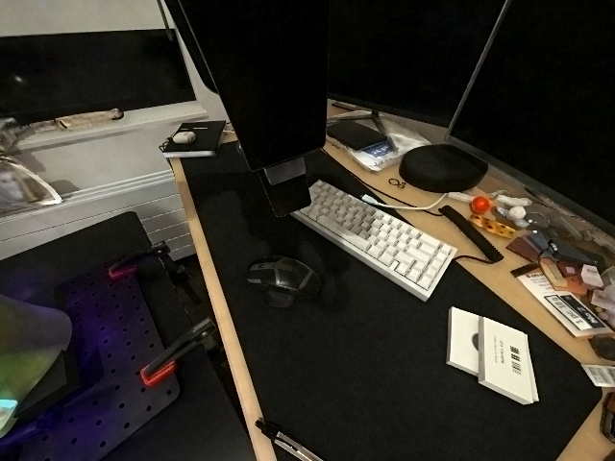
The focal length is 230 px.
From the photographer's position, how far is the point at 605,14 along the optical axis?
310mm

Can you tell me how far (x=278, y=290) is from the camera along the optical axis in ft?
1.203

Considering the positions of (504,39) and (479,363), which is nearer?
(479,363)

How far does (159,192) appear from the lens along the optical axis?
35.20 inches

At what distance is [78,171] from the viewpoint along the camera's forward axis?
32.78 inches

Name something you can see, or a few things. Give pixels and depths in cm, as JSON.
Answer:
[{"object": "pen", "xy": [298, 448], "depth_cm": 24.4}, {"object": "small white carton", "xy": [499, 363], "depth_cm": 28.5}, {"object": "white keyboard", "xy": [360, 235], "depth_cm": 43.1}, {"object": "black round pouch", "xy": [447, 177], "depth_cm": 53.6}, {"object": "grey-blue angular toy", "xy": [535, 238], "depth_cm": 44.7}]

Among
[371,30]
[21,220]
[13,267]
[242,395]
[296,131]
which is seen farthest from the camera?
[21,220]

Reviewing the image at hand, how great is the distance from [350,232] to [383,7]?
1.746ft

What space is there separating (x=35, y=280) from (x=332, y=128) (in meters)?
0.779

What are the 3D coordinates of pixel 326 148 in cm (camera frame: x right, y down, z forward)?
(6.0, -26.4, 72.9)

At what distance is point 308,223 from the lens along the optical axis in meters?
0.474

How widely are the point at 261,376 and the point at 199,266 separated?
1.159 m

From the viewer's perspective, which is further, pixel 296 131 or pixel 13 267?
pixel 13 267

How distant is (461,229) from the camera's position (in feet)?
1.557

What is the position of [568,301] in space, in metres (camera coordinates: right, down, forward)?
(0.420, 0.114, 0.366)

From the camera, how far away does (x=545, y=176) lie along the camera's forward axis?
41.4cm

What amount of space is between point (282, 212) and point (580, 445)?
433 mm

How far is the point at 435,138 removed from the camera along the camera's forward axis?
828 mm
